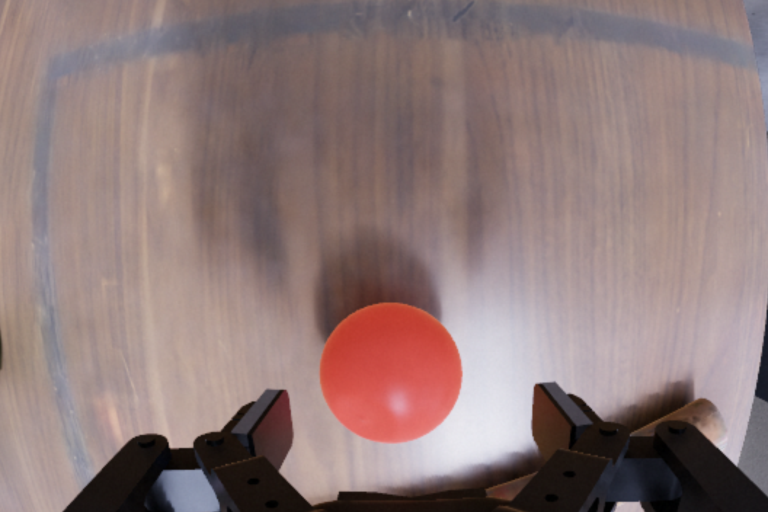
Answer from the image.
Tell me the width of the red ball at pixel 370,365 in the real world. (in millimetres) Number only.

58

